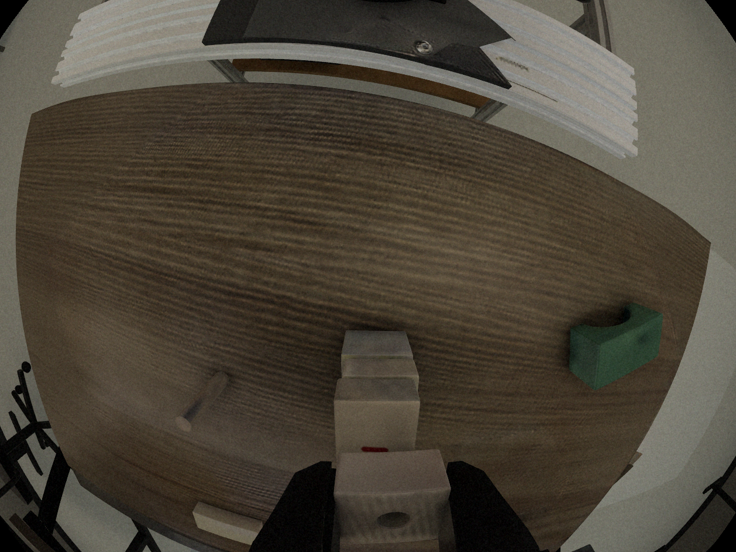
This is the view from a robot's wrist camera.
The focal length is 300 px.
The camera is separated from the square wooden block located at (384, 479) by 6.7 centimetres.
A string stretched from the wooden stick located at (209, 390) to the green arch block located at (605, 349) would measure 21.2 centimetres.
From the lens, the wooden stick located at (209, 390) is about 13.5 centimetres away.
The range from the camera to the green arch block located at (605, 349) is 12.3 centimetres.
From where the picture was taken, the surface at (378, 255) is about 14.4 centimetres away.
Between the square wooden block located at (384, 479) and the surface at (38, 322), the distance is 31.8 centimetres.
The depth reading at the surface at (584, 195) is 13.7 centimetres.
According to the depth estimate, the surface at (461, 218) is 14.1 centimetres from the camera.
